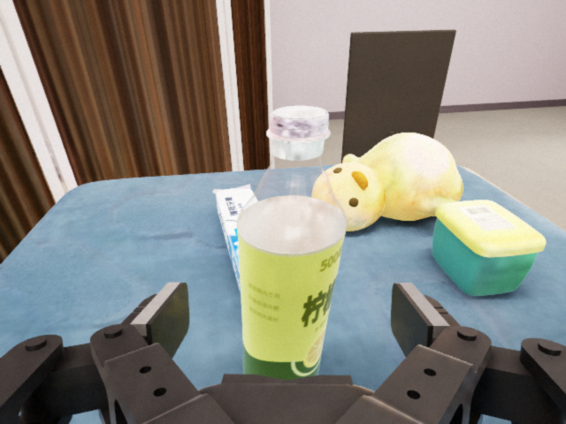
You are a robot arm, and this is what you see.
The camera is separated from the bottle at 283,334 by 20.5 centimetres.
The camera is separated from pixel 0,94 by 70.0 centimetres.
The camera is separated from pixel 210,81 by 106.6 centimetres.
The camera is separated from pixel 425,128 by 127.7 centimetres.
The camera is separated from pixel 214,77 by 107.0 centimetres.
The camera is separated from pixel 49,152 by 79.3 centimetres.
